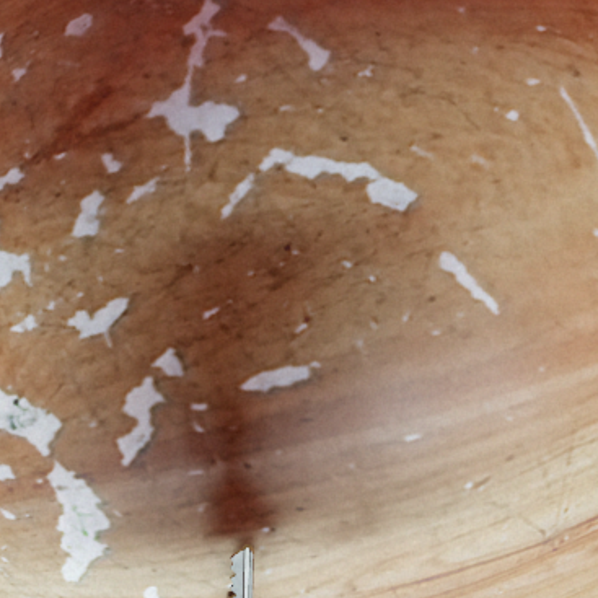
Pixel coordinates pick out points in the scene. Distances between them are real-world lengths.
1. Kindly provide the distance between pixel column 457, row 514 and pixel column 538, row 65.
about 11.2 cm
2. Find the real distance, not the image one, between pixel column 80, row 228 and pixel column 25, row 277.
about 1.7 cm
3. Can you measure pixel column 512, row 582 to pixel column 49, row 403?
about 13.9 cm
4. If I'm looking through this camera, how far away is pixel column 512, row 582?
about 11.5 cm
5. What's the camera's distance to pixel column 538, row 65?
about 9.3 cm
